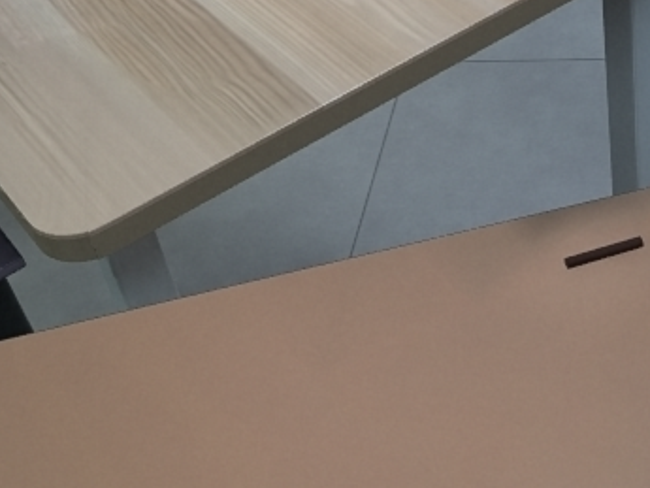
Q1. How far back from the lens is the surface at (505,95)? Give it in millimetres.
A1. about 2113 millimetres

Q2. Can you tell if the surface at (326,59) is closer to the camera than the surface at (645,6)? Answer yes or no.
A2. yes

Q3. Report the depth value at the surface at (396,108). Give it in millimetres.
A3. about 2140 millimetres

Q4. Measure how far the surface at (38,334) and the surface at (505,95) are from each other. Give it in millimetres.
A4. about 1428 millimetres

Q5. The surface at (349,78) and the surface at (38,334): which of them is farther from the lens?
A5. the surface at (349,78)

